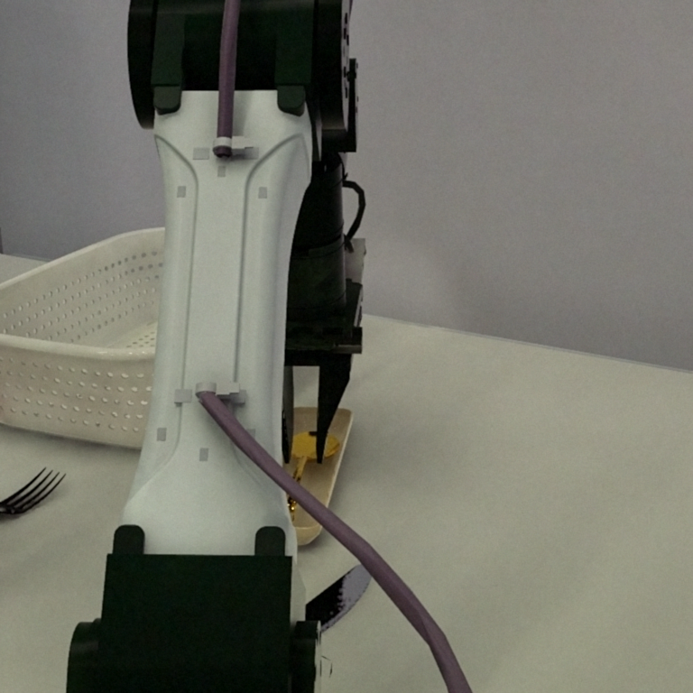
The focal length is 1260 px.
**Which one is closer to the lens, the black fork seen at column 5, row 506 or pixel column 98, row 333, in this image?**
black fork seen at column 5, row 506

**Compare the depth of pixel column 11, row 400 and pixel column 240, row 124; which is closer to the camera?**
pixel column 240, row 124

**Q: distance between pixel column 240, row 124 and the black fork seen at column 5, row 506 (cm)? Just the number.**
44.7

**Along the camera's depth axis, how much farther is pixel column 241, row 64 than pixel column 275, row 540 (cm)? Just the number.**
8.3

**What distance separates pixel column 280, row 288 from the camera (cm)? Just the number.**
50.3

